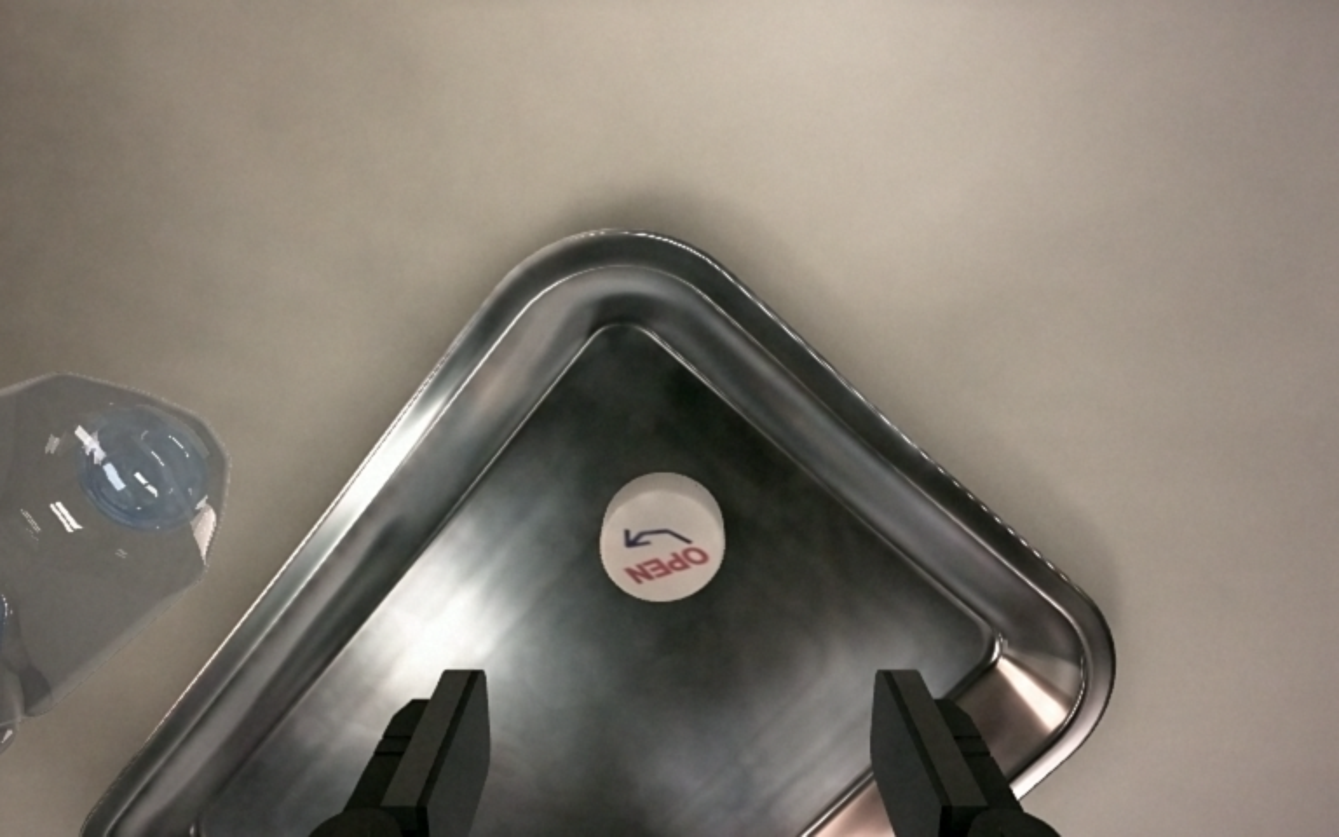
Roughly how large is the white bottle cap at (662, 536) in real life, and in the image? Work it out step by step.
True span ~ 3.3 cm
Edge pixels: (662, 472), (662, 601)
Apparent span = 601 - 472 = 129 px
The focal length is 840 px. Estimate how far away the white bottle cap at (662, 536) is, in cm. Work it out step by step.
Distance from the camera = focal length * true span / apparent span = 840 * 3.3 / 129 = 21.5 cm
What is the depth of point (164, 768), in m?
0.222
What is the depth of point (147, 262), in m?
0.205
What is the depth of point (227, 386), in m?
0.214
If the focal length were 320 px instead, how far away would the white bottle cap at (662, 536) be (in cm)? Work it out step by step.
Distance from the camera = focal length * true span / apparent span = 320 * 3.3 / 129 = 8.2 cm
